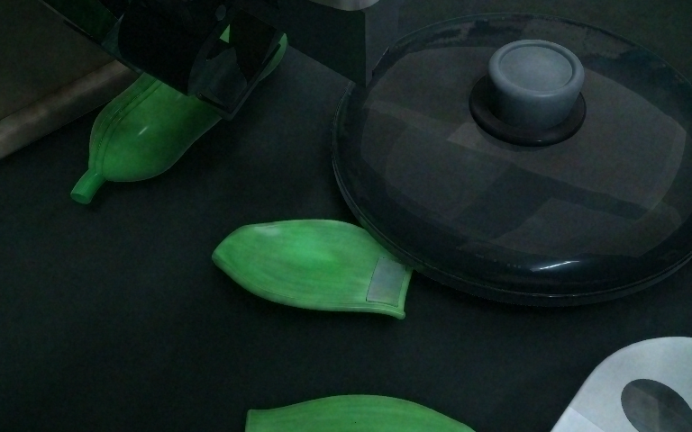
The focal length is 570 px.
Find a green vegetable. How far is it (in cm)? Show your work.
Position in the image: (375, 276)
Endpoints: (213, 252), (411, 274)
Size in the image = sqrt((411 - 213)^2 + (274 - 252)^2) = 199 px
Physical size: about 5.5 cm
Depth = focal length * physical size / size in the image = 570 * 5.5 / 199 = 15.8 cm
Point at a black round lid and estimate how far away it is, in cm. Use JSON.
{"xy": [477, 198], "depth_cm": 14.8}
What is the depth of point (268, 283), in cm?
15.2
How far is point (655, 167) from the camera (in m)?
0.150
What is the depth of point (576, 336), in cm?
14.5
